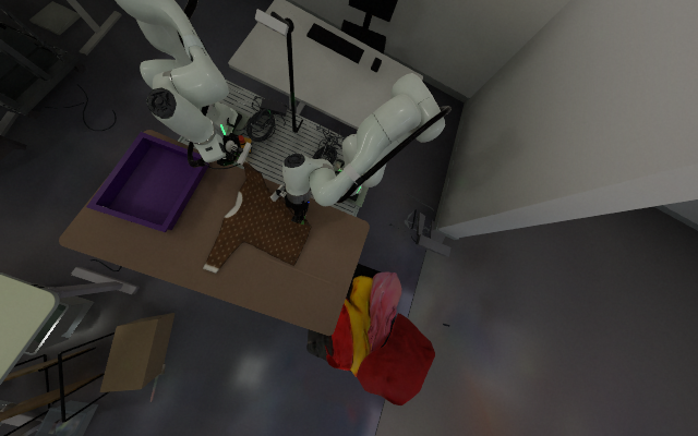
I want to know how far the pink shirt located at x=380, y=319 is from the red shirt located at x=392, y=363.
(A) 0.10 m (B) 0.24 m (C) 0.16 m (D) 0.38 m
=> B
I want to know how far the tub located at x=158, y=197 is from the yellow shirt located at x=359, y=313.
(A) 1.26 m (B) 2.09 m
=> A
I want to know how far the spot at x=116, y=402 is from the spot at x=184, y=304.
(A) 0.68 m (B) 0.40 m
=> A
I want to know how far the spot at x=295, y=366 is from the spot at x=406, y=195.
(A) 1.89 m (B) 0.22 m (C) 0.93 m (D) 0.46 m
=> A
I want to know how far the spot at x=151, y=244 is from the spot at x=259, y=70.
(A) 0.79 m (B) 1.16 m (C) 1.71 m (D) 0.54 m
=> B
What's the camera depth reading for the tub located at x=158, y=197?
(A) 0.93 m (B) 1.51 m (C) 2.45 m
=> A
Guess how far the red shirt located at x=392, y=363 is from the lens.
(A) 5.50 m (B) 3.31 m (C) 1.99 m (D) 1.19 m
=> D
